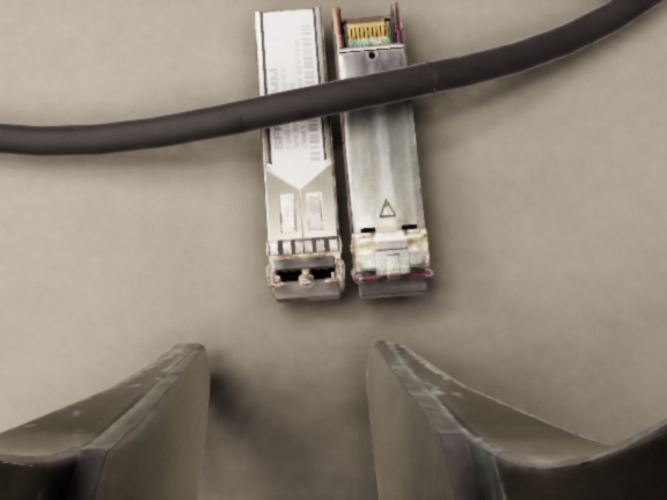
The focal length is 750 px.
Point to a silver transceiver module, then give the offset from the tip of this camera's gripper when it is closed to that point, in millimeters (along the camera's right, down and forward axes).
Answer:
(309,226), offset (4, -20, 6)

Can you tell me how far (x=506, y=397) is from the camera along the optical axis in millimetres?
147

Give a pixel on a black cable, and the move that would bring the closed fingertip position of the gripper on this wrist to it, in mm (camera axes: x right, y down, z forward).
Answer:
[353, 96], offset (12, -43, 2)

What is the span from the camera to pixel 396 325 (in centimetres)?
14.9

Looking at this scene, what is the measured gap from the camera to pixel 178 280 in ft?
0.490

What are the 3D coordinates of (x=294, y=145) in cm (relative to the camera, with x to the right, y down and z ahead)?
(-0.7, -2.0, 14.4)

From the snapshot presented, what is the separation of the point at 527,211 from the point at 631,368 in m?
0.036

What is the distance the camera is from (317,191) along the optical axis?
142 millimetres

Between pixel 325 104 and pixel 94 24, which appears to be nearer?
pixel 325 104

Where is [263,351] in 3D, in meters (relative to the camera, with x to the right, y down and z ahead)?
(-0.014, 0.020, 0.147)

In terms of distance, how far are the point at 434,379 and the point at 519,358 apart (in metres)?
0.047

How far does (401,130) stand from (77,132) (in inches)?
2.47

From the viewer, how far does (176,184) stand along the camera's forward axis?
15.2cm

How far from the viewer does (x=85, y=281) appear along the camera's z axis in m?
0.149

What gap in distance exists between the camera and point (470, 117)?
15.6 centimetres

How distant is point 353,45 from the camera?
0.151 m

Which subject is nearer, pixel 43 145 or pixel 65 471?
pixel 65 471

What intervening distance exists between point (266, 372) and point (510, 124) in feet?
0.231

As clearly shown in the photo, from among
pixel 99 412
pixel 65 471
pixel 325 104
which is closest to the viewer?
pixel 65 471
